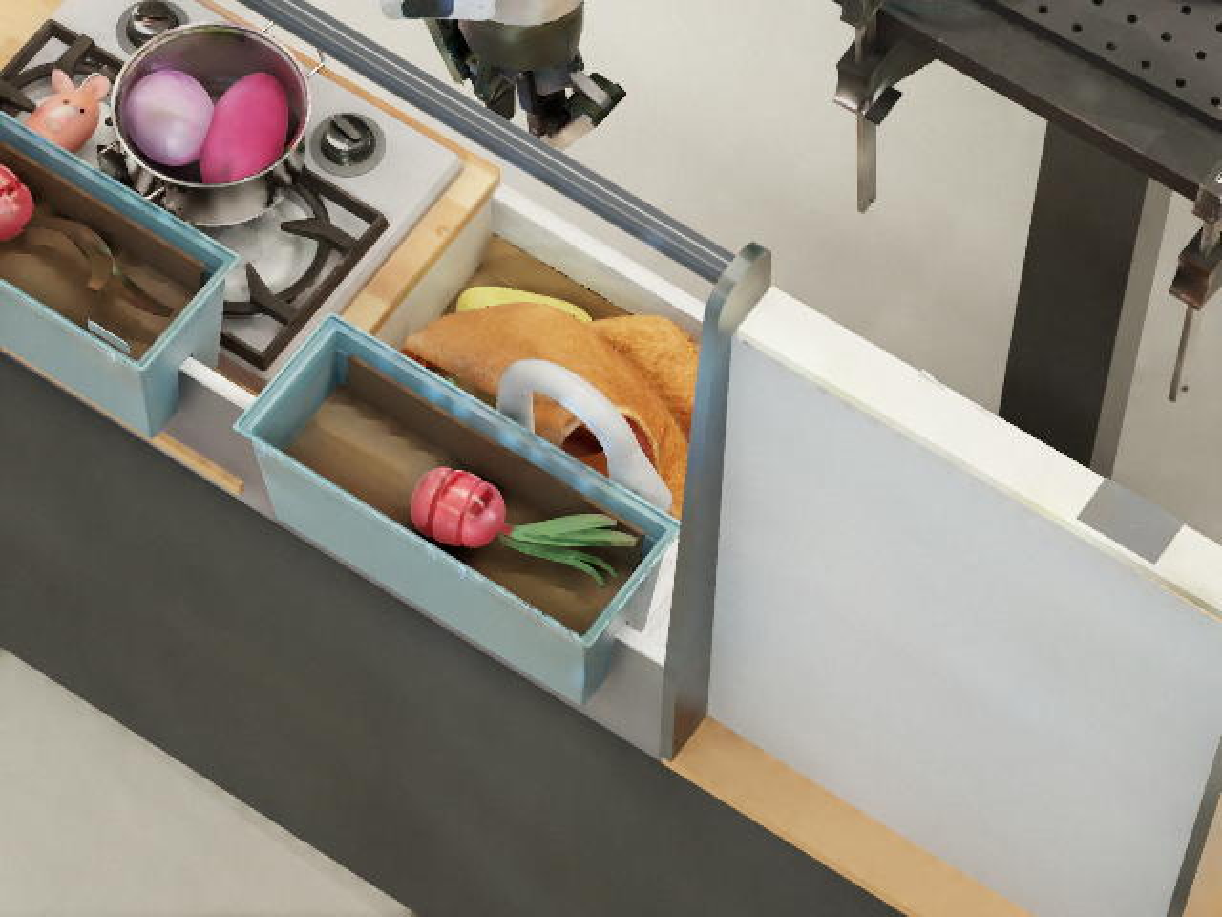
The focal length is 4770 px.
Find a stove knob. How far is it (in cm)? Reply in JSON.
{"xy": [337, 140], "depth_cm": 313.1}
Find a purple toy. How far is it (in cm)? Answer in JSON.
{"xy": [168, 132], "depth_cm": 306.6}
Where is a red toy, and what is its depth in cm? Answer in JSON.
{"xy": [436, 511], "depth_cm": 284.9}
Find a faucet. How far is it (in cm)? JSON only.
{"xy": [623, 469], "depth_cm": 284.3}
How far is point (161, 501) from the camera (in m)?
3.154
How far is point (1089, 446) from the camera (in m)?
3.510
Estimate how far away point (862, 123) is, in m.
3.141
